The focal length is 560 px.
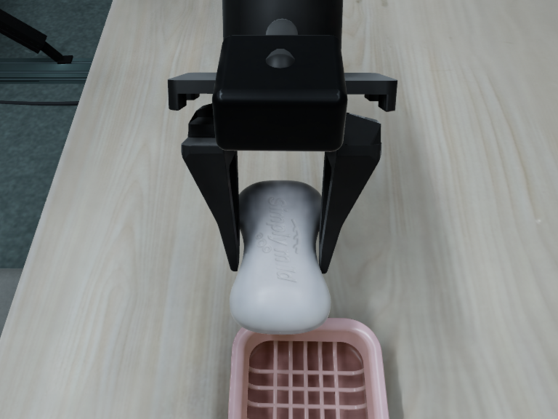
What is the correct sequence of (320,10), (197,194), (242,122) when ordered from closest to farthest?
(242,122), (320,10), (197,194)

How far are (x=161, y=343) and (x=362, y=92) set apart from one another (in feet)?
0.671

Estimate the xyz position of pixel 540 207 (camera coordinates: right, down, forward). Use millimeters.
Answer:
(189, -1, 414)

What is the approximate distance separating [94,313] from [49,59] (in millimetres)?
1327

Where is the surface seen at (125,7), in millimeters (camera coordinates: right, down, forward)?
(-162, -212, 579)

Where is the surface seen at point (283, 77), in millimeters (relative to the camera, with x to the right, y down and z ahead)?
(1, -41, 175)

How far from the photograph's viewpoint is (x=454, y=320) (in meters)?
0.360

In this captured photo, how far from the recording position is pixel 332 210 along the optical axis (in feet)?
0.884

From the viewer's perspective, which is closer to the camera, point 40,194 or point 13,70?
point 40,194

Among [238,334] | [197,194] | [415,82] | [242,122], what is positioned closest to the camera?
[242,122]

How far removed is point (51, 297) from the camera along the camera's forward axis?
0.370 m

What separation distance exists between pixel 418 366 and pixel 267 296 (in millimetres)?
127

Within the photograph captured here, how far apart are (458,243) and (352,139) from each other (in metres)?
0.182

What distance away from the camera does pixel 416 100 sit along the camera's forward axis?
0.485m

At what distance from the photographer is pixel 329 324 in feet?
1.059

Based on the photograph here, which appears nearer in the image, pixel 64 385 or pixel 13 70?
pixel 64 385

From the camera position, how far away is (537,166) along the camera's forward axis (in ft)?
1.437

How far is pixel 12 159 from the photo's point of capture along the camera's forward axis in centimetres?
129.3

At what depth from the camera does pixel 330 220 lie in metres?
0.273

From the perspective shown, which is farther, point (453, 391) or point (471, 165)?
point (471, 165)

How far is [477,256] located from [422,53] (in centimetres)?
22.3

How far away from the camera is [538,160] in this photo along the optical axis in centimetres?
44.2

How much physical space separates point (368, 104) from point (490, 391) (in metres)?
0.252
